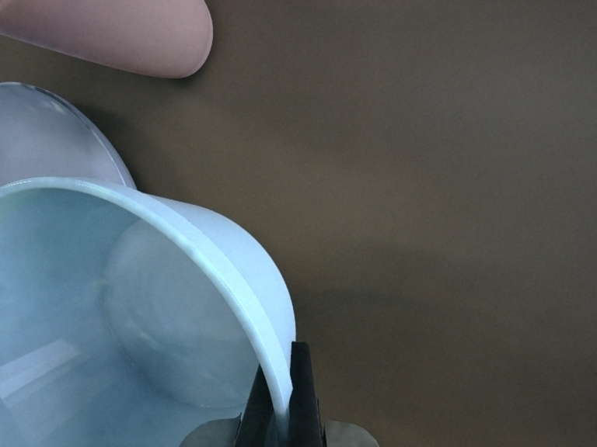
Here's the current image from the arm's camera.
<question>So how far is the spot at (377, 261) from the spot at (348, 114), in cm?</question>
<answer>Measured in 3D, the distance from the spot at (377, 261) to the spot at (348, 114) is 9.2 cm.</answer>
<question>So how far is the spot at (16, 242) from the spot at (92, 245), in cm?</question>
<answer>Measured in 3D, the distance from the spot at (16, 242) to the spot at (92, 245) is 2.4 cm.</answer>
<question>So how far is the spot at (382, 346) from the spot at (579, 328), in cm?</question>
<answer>Measured in 3D, the distance from the spot at (382, 346) to the spot at (579, 328) is 10.6 cm.</answer>
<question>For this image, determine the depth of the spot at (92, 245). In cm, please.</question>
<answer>The camera sees the spot at (92, 245) at a depth of 11.3 cm.</answer>
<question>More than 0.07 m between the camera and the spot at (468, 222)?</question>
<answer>Yes.</answer>
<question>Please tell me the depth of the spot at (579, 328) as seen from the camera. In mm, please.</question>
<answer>The estimated depth of the spot at (579, 328) from the camera is 148 mm.</answer>
